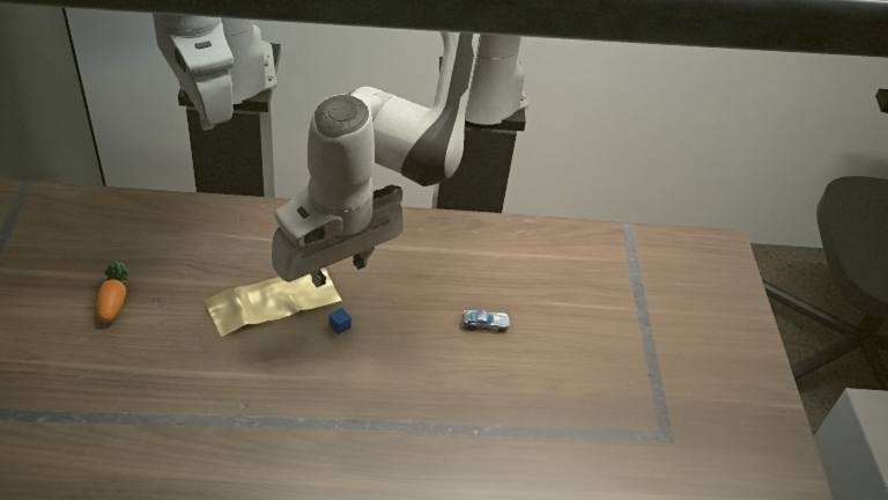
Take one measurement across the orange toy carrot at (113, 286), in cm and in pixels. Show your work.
Actual span ~ 9.6 cm
Edges: (103, 321), (121, 263)
Span in the image = sqrt((121 - 103)**2 + (321 - 263)**2) = 61 px
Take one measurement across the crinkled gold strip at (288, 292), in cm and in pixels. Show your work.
Actual span ~ 19.6 cm
Edges: (211, 316), (331, 280)
Span in the image = sqrt((331 - 211)**2 + (316 - 280)**2) = 125 px
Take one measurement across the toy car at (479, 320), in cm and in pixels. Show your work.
Actual span ~ 7.6 cm
Edges: (461, 319), (509, 323)
Span in the image = sqrt((509 - 461)**2 + (323 - 319)**2) = 48 px
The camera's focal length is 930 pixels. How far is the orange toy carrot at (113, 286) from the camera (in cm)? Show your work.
Depth = focal length * actual span / span in the image = 930 * 9.6 / 61 = 146.4 cm
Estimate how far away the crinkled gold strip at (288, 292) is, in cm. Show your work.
Depth = focal length * actual span / span in the image = 930 * 19.6 / 125 = 145.8 cm
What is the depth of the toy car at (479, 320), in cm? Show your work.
Depth = focal length * actual span / span in the image = 930 * 7.6 / 48 = 147.2 cm
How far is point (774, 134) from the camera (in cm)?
264.6
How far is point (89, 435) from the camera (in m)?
1.27
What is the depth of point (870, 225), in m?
2.34
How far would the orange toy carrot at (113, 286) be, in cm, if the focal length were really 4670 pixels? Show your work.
Depth = focal length * actual span / span in the image = 4670 * 9.6 / 61 = 735.0 cm
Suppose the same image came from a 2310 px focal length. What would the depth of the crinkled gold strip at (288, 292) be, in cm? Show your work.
Depth = focal length * actual span / span in the image = 2310 * 19.6 / 125 = 362.2 cm
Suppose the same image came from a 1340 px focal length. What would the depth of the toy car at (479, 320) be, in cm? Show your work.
Depth = focal length * actual span / span in the image = 1340 * 7.6 / 48 = 212.2 cm
